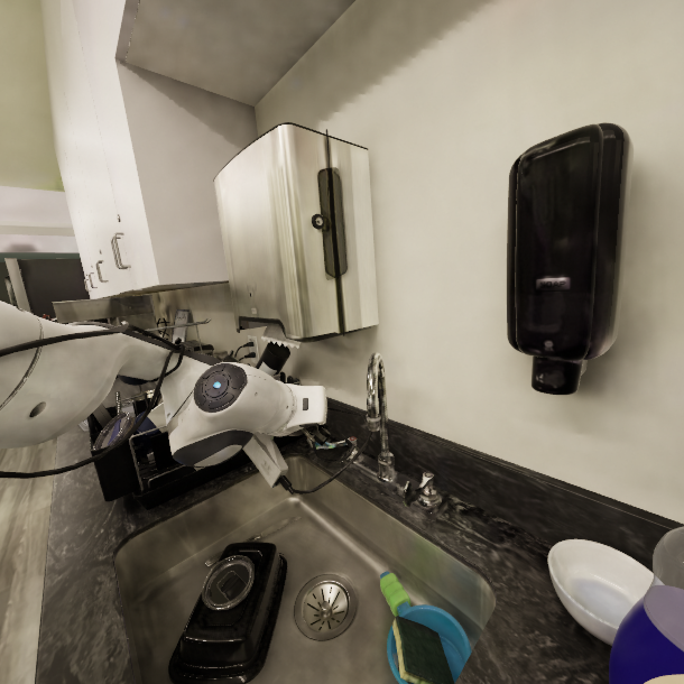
Operator: does the cabinet door at pixel <137, 265> sit further than 40 cm away from the lens
A: Yes
B: No
Robot: A
Operator: i need the depth for the wall cupboard door at pixel <67, 79>
A: 126.8 cm
B: 72.0 cm
Robot: A
Operator: Can you tell how far the surface at <545, 295> is from the camera?
A: 5.1 cm
B: 9.5 cm
C: 33.1 cm
D: 17.8 cm
Robot: C
Operator: Is it the case that the black tray at pixel <233, 638> is closer to the camera than the round clear lid at pixel <233, 575>?
A: No
B: Yes
Robot: B
Operator: The wall cupboard door at pixel <67, 79> and the black tray at pixel <233, 638>: distance?
A: 382.5 cm
B: 726.9 cm
C: 201.2 cm
D: 105.9 cm
Robot: C
Operator: The surface at <619, 194> vs the surface at <546, 56>: is the first one farther from the camera?
A: Yes
B: No
Robot: B
Operator: Who's farther from the camera here, the surface at <576, 275> or the surface at <157, 511>?
A: the surface at <576, 275>
B: the surface at <157, 511>
Robot: B
Operator: Need the farther of the surface at <40, 435> and the surface at <483, 513> from the camera.
A: the surface at <483, 513>
B: the surface at <40, 435>
Robot: A
